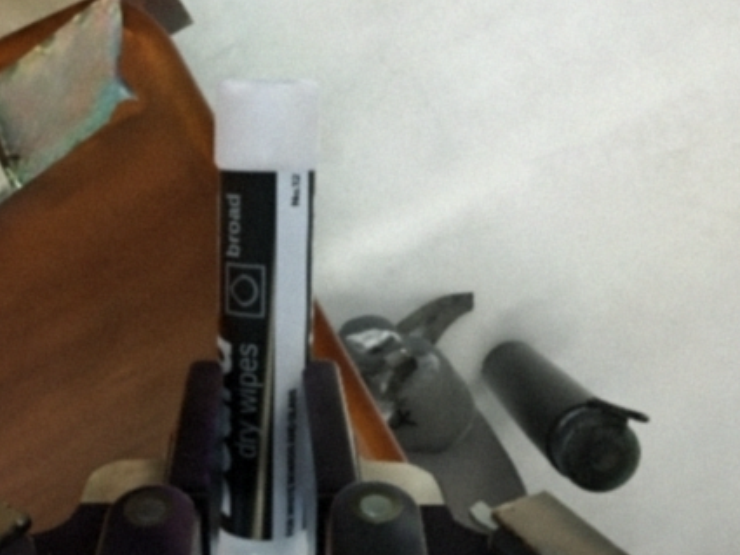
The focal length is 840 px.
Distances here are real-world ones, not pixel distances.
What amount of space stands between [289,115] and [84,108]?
6.1 centimetres

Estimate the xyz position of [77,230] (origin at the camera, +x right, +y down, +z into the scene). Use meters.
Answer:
(-0.064, -0.010, 0.177)

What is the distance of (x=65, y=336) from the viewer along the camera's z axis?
0.18 meters

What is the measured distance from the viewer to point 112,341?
0.18 meters

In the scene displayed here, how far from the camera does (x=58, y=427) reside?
0.18 meters

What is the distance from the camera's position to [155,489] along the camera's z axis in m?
0.11

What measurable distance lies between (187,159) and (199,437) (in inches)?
2.87

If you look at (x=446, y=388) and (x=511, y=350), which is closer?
(x=446, y=388)

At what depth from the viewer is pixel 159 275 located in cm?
18.1

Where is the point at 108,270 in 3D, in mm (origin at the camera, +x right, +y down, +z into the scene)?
(-58, -2, 179)

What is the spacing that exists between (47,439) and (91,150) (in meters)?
0.07

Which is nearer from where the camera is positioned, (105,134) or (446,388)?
(105,134)

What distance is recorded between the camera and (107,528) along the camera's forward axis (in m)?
0.10

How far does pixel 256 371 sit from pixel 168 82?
0.231ft

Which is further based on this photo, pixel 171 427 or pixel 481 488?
pixel 481 488

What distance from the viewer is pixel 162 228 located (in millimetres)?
179

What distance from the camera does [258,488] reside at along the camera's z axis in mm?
145

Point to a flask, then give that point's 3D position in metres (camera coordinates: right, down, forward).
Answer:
(566, 439), at (0.171, 0.143, 0.770)
